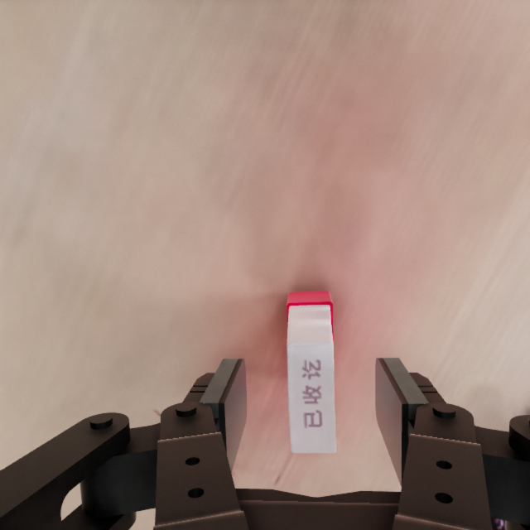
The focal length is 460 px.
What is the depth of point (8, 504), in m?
0.077
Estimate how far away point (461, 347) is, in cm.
19.2
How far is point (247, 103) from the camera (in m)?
0.184
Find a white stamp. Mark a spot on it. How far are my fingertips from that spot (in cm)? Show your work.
Where the fingertips would meet: pixel (310, 392), depth ≈ 14.7 cm
White stamp: pixel (307, 412), depth ≈ 13.3 cm
Forward = object depth - fingertip depth = 13.3 - 14.7 = -1.4 cm
Right of the fingertips ≈ -0.2 cm
Down from the fingertips ≈ 0.2 cm
Total distance = √(forward² + right² + down²) = √((-1.4)² + (-0.2)² + 0.2²) = 1.4 cm
